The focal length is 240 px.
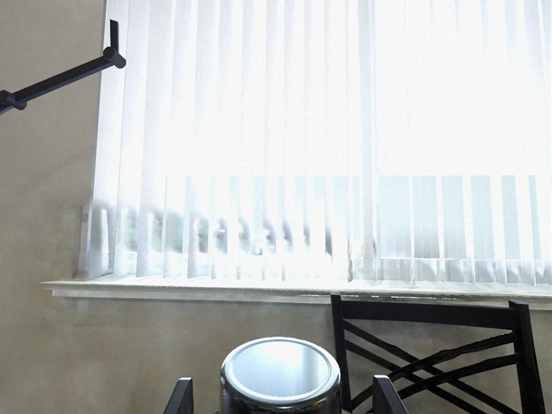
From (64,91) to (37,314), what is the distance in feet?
2.42

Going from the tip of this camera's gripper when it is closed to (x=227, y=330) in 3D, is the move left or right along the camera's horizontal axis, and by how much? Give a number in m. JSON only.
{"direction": "left", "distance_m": 0.150}

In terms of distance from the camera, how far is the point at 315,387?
0.15 m

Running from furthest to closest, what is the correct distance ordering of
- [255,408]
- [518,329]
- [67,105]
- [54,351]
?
[67,105]
[54,351]
[518,329]
[255,408]

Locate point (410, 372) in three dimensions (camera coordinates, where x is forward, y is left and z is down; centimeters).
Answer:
(60.9, -34.2, 42.2)

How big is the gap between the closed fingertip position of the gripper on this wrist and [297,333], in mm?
654

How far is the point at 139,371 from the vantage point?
732mm

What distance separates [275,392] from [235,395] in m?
0.02

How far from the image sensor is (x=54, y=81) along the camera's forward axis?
0.59 metres

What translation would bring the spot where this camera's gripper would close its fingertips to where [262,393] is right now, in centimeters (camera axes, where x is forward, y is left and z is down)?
(1.6, 1.1, 2.4)

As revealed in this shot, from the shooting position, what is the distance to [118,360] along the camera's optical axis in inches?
29.09

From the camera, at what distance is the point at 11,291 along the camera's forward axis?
77.3 cm

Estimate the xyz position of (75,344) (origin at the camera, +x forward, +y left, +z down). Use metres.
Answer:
(0.750, 0.629, 0.430)

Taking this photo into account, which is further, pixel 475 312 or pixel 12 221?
pixel 12 221

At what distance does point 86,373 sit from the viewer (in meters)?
0.74

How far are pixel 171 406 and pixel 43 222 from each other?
0.99m

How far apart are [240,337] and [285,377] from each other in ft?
2.09

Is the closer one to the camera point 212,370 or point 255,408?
point 255,408

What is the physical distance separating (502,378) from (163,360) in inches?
38.66

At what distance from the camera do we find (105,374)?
73.8 centimetres

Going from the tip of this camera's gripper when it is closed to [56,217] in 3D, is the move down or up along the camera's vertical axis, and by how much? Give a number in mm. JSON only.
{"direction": "up", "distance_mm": 54}

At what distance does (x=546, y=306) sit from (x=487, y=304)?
6.59 inches

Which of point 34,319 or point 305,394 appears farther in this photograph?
point 34,319

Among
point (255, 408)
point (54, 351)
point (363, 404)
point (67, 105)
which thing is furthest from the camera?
point (67, 105)

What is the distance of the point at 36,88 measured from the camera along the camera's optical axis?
1.935ft

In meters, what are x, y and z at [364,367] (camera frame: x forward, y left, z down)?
(0.695, -0.258, 0.466)

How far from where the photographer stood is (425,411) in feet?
2.22
